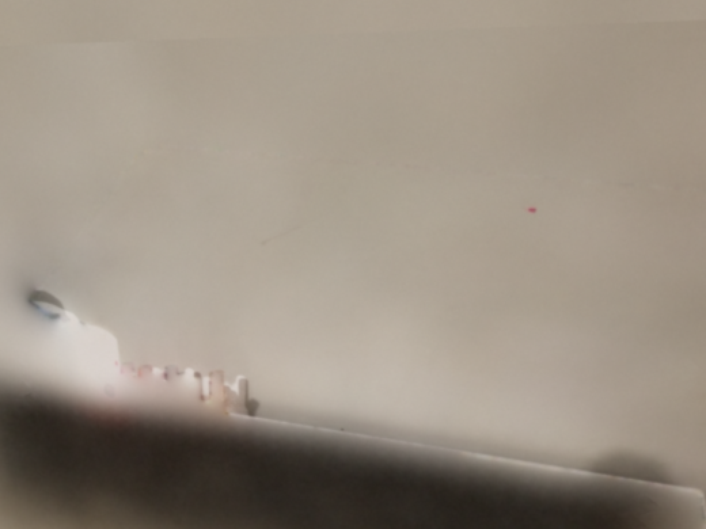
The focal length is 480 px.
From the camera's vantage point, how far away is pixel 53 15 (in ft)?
2.071

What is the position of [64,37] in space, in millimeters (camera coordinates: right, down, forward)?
(-397, -305, 635)

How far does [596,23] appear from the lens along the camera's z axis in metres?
0.560

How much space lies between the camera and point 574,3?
0.559m

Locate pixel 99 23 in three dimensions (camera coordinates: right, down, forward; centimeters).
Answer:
(-34.0, -31.4, 62.6)

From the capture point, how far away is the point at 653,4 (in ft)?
1.810

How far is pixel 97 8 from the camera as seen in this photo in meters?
0.622

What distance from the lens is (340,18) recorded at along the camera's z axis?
58.9 centimetres

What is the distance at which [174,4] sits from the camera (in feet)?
1.999

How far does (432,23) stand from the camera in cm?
57.9

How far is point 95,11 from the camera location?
623 millimetres
